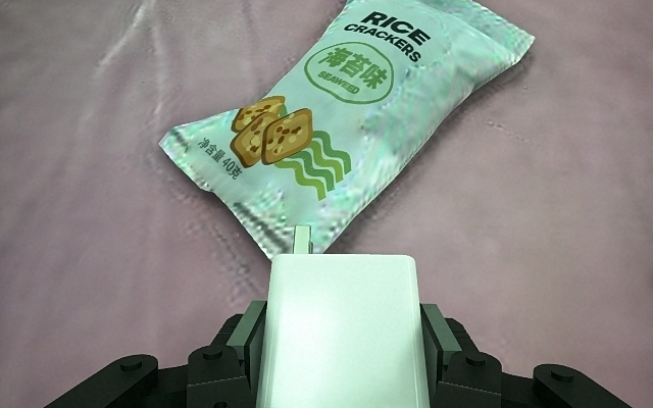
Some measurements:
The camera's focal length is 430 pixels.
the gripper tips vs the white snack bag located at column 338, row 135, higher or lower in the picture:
Lower.
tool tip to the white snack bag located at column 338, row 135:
11.3 cm.
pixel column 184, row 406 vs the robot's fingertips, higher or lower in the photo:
Lower.
